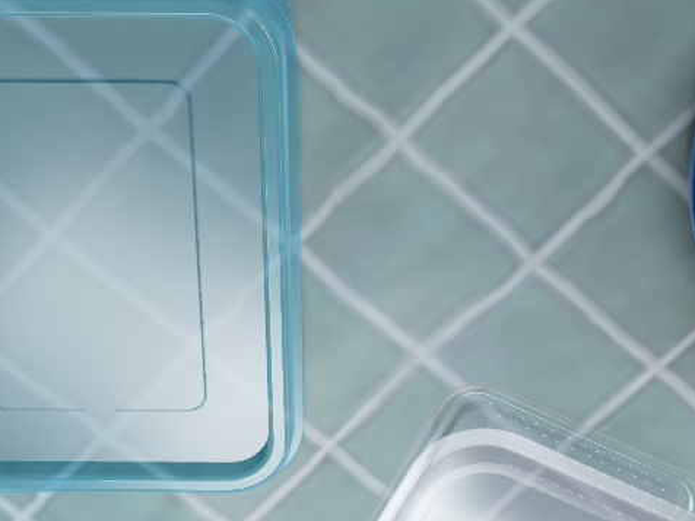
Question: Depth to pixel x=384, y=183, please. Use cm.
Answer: 36 centimeters

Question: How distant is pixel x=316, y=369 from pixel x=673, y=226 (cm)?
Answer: 10 centimeters

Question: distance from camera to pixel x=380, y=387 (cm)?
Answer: 38 centimeters

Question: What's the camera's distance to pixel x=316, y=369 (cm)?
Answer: 38 centimeters

